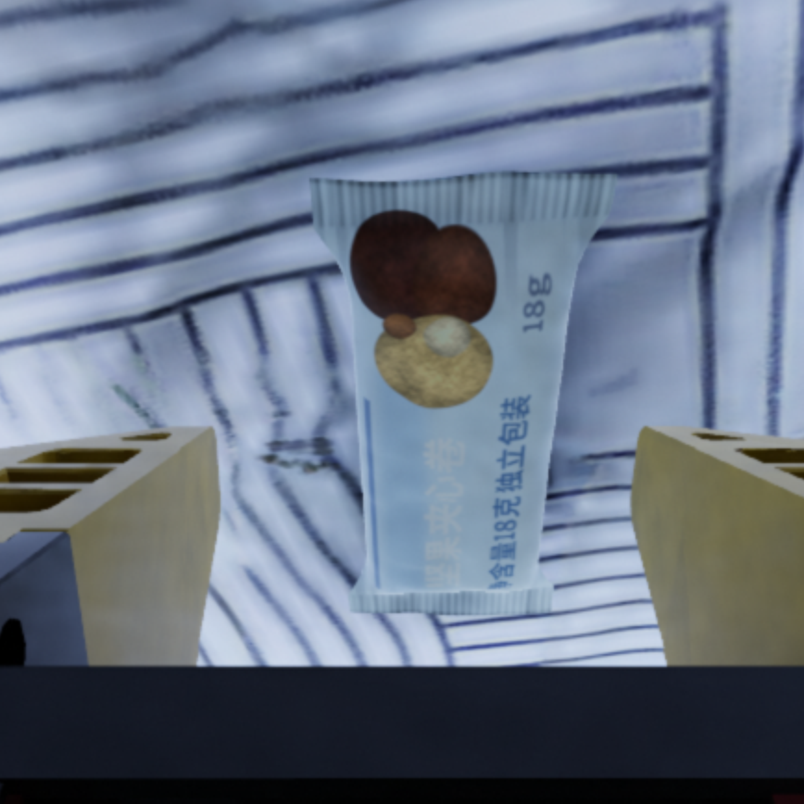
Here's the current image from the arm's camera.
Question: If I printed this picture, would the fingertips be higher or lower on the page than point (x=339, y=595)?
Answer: Higher

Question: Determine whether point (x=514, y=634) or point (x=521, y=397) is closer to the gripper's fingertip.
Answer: Point (x=521, y=397)

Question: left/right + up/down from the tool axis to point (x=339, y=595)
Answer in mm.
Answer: 14 millimetres left, then 66 millimetres down

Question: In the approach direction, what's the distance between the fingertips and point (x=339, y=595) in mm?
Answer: 57 millimetres

